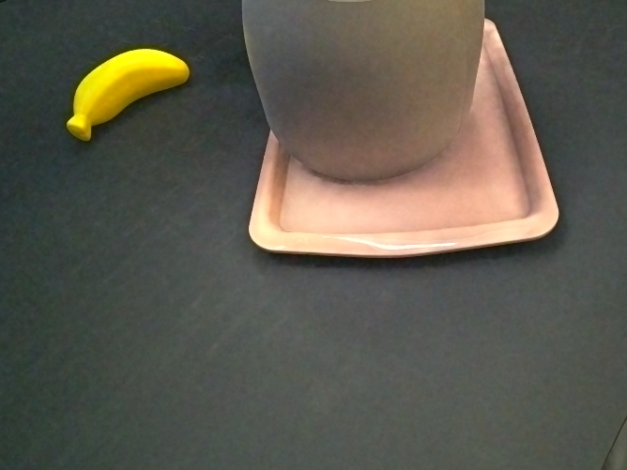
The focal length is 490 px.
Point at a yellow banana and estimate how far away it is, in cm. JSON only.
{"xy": [160, 68], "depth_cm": 36.3}
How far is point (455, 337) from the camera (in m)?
0.20
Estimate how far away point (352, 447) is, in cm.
17.9
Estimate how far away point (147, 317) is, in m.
0.23
